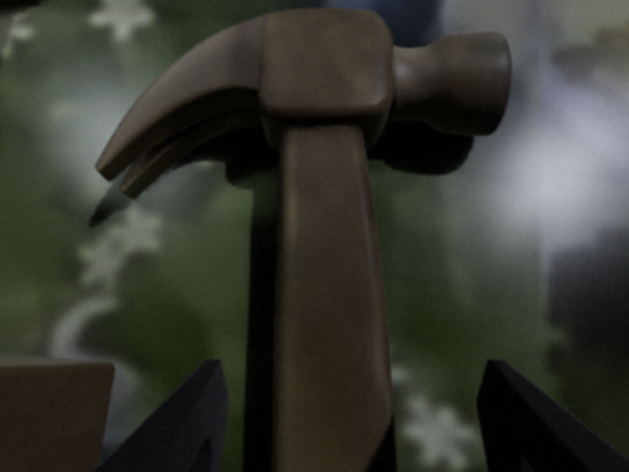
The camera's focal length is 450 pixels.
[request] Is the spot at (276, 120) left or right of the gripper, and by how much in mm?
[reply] Roughly 20 mm to the left.
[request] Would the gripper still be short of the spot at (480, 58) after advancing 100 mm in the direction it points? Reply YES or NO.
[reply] NO.
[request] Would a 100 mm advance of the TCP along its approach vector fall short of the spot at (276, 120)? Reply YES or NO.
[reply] NO.
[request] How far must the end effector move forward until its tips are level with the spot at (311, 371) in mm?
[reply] Something like 15 mm.
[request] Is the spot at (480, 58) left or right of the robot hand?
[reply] Going by the photo, right.
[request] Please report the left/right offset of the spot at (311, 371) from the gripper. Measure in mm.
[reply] Maybe 10 mm to the left.
